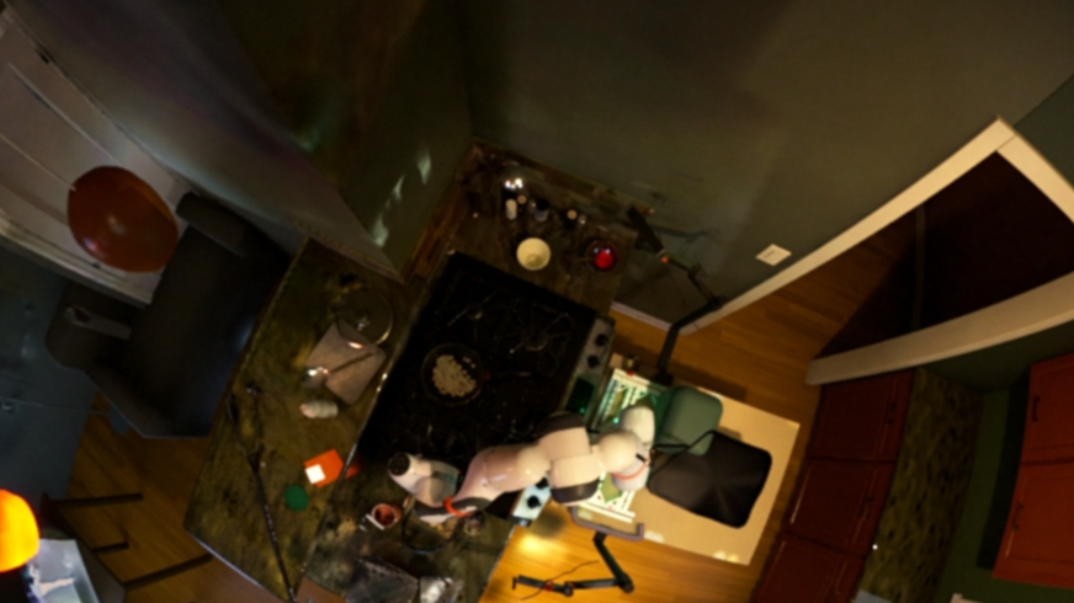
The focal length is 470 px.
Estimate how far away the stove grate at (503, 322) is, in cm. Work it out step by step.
True span ~ 45.5 cm
Endpoints: (443, 297), (565, 349)
Span in the image = sqrt((565 - 443)**2 + (349 - 297)**2) = 133 px
Distance = focal length * true span / span in the image = 470 * 45.5 / 133 = 160.8 cm
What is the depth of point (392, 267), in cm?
134.9
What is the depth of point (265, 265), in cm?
229.7
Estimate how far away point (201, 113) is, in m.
0.804
